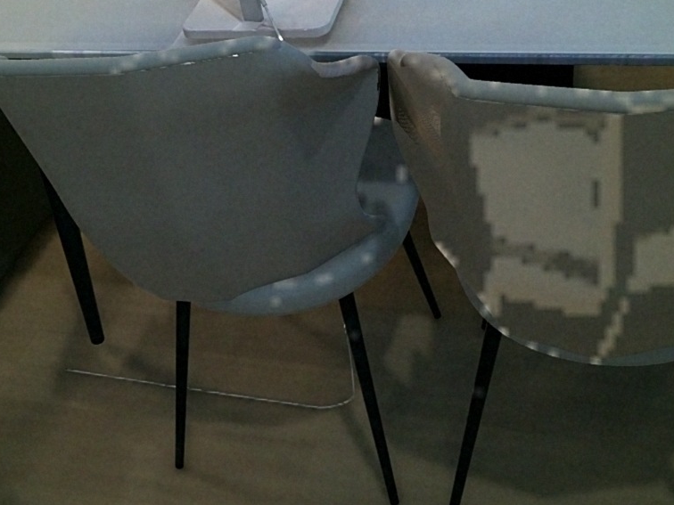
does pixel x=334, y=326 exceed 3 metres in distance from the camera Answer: No
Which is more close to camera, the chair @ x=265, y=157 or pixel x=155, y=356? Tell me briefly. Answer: Going with the chair @ x=265, y=157.
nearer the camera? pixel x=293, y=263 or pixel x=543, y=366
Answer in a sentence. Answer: Pixel x=293, y=263 is closer to the camera.
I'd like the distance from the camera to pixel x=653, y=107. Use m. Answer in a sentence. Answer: I'd estimate 0.76 metres.
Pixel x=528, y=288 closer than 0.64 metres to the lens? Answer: No
